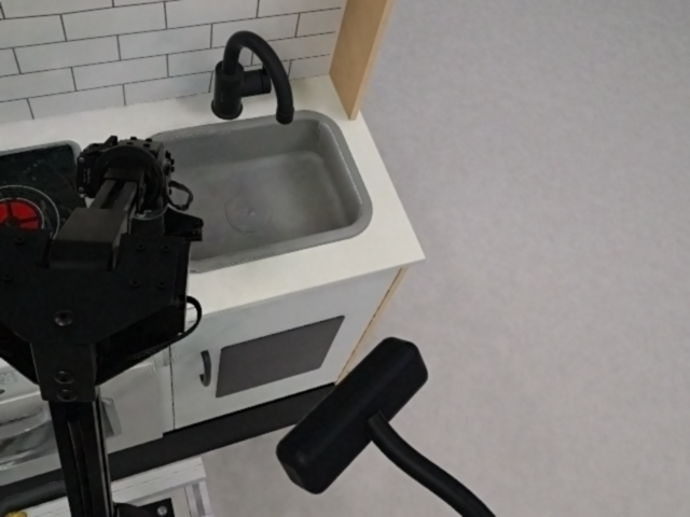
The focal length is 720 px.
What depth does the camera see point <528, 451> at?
1.46 metres
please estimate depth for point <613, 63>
2.04 metres
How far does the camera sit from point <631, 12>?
2.16 metres
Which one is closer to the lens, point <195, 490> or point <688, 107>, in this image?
point <195, 490>
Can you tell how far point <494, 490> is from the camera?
1.41 metres
